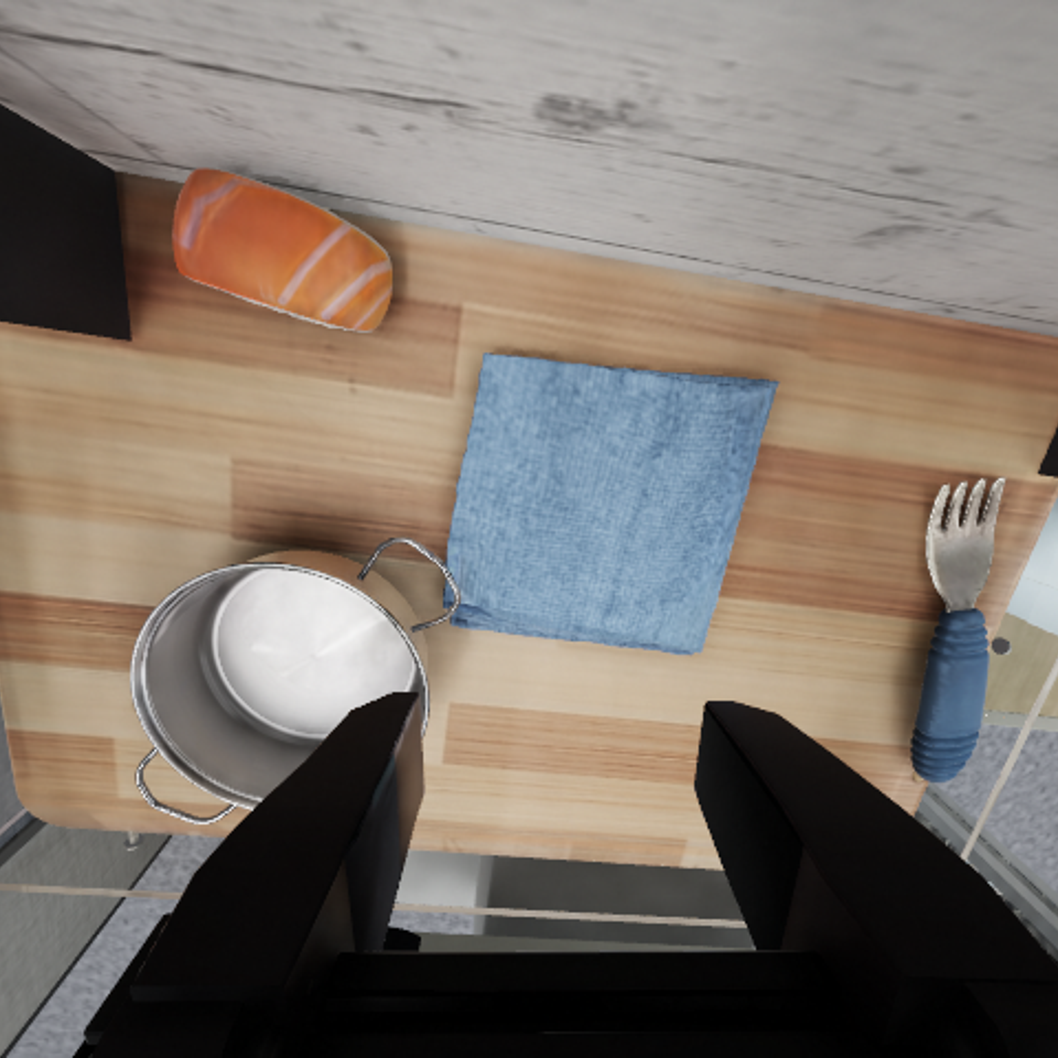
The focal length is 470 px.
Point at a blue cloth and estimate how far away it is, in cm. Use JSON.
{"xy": [640, 494], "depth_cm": 17.0}
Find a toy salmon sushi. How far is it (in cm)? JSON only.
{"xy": [325, 252], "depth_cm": 13.0}
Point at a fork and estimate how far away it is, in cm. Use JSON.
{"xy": [962, 640], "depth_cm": 18.3}
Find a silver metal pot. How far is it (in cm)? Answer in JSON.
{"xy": [221, 713], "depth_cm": 18.6}
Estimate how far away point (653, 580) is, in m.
0.179
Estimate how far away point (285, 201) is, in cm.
12.4
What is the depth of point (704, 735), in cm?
8.6
